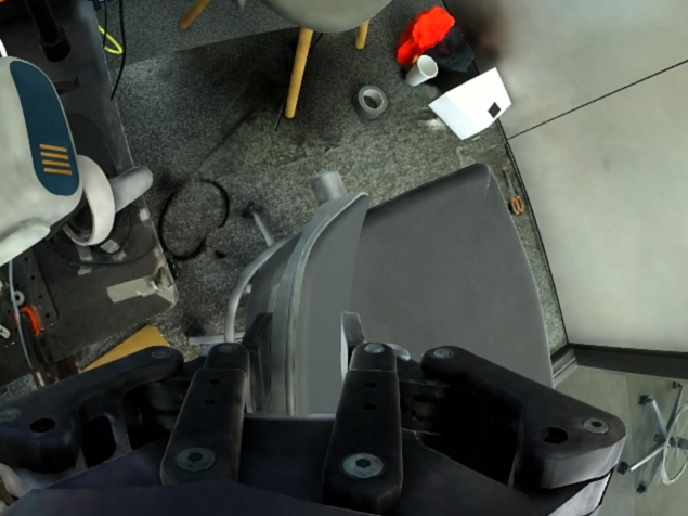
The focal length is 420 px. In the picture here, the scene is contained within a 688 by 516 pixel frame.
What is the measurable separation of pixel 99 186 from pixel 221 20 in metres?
1.225

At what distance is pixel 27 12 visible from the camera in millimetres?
419

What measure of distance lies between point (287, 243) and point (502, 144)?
154.7 centimetres

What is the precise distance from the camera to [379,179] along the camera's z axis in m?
1.453

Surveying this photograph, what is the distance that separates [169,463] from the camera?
2.15 inches

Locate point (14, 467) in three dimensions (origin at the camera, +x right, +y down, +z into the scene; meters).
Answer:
(-0.065, 0.043, 0.059)

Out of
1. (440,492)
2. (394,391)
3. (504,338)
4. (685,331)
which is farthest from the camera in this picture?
(685,331)

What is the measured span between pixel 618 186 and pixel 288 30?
1315mm

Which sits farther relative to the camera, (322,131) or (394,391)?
(322,131)

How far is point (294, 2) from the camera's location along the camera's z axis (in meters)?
0.864

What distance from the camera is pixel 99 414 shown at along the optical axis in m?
0.083

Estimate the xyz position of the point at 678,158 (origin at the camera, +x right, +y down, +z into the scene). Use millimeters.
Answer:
(1068, -301, 1023)

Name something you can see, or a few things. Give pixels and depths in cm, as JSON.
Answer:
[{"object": "red-orange crumpled cloth", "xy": [410, 43], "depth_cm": 143.8}, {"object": "white carton", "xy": [487, 88], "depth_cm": 152.1}, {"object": "orange bar", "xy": [10, 7], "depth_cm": 38.5}, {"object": "headset", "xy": [12, 102], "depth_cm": 24.9}]

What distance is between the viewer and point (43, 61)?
440 mm

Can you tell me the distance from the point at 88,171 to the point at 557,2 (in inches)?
60.60

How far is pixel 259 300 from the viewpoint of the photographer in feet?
1.323

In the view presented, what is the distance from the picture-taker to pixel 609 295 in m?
1.467

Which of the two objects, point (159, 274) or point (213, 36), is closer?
point (159, 274)
